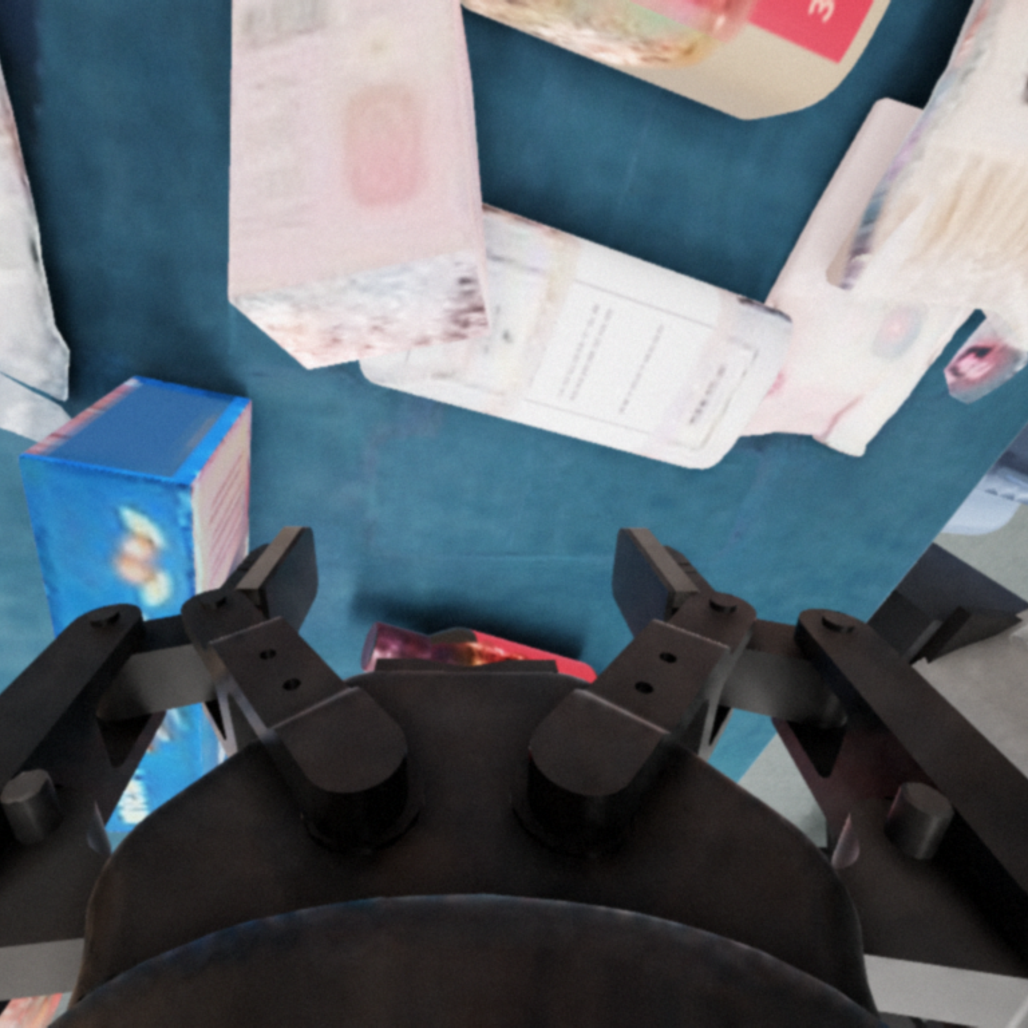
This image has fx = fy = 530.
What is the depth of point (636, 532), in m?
0.139
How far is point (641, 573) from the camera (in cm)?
12.7
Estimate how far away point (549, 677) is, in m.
0.085
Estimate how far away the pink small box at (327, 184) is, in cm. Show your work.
Physical size ≈ 7.0 cm
Edges: (230, 184), (480, 184)
Size in the image = 480 - 230 = 250 px
Depth = focal length * physical size / size in the image = 530 * 7.0 / 250 = 14.8 cm
